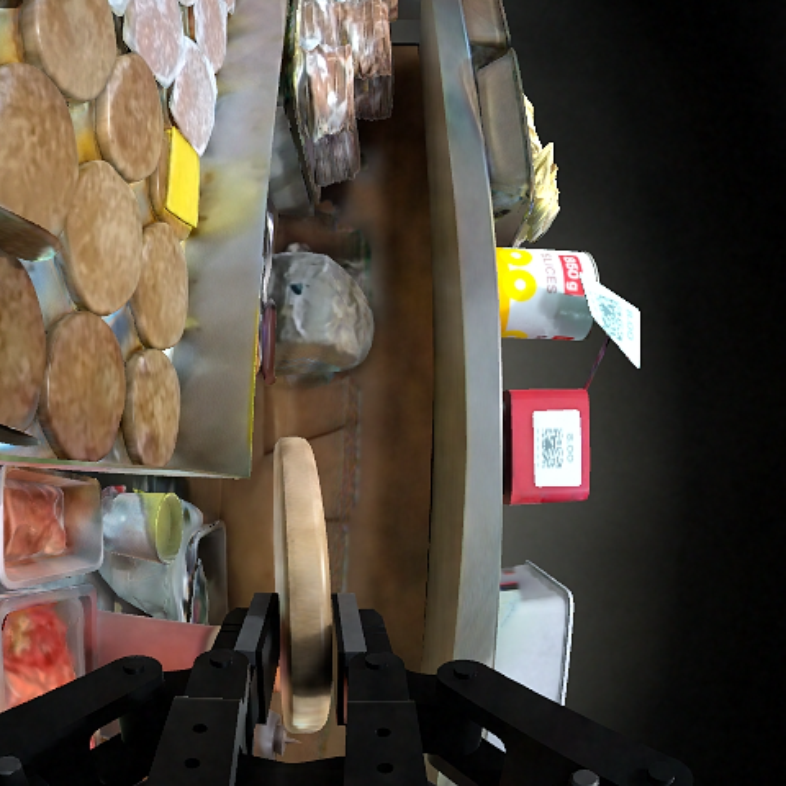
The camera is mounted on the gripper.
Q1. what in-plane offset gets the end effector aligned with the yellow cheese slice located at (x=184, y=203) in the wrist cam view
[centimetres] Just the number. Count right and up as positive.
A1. -11.7, 22.0

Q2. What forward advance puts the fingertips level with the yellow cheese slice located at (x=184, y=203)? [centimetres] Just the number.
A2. 31.2

